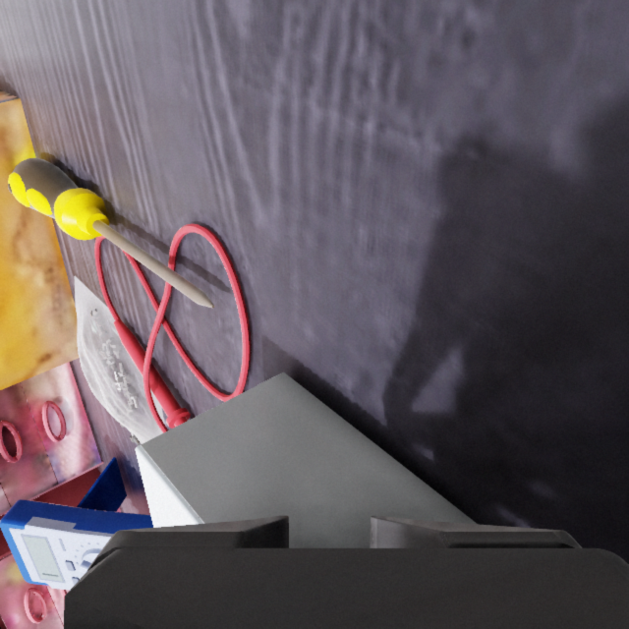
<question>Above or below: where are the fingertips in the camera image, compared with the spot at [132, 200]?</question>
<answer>below</answer>
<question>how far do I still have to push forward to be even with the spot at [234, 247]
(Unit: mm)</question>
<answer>approx. 74 millimeters</answer>
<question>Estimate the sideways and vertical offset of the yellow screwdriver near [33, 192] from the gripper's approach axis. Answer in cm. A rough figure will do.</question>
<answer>left: 16 centimeters, up: 11 centimeters</answer>
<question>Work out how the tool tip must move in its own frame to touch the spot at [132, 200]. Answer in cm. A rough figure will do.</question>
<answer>left: 9 centimeters, up: 10 centimeters, forward: 14 centimeters</answer>
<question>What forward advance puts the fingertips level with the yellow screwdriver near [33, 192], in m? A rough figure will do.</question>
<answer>approx. 0.19 meters</answer>
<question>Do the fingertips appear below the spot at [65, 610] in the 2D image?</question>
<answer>no</answer>
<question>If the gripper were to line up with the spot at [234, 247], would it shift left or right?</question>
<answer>left</answer>
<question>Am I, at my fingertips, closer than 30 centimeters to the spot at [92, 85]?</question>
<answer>yes</answer>
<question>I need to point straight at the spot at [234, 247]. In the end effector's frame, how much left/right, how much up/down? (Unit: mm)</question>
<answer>left: 33 millimeters, up: 77 millimeters</answer>
